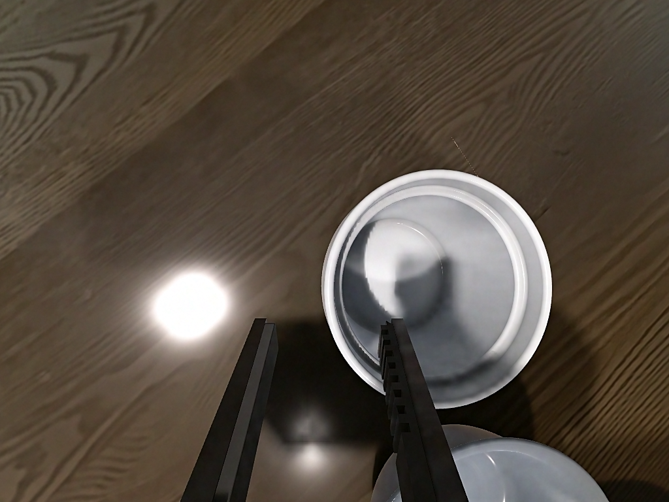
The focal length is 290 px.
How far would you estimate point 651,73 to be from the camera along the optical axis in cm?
19.2

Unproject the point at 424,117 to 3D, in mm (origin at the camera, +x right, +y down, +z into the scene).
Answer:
(53, -79, 173)

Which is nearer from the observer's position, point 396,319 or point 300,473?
point 396,319

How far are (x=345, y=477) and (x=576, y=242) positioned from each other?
7.77 inches

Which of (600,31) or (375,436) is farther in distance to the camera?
(600,31)

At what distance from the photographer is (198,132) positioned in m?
0.158

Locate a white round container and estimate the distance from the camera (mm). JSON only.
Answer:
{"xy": [438, 223], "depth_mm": 151}

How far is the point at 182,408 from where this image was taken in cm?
15.5

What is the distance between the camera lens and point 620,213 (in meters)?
0.188

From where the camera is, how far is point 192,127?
6.22 inches

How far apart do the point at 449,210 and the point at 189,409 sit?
0.165 m

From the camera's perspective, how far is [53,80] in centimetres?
15.0

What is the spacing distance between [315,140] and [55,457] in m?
0.211

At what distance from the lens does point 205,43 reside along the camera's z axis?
15.9 cm

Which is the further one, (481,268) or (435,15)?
(435,15)

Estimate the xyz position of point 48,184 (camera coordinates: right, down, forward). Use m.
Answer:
(-0.145, -0.034, 0.149)

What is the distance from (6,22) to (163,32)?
74 millimetres

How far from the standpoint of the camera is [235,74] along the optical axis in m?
0.161
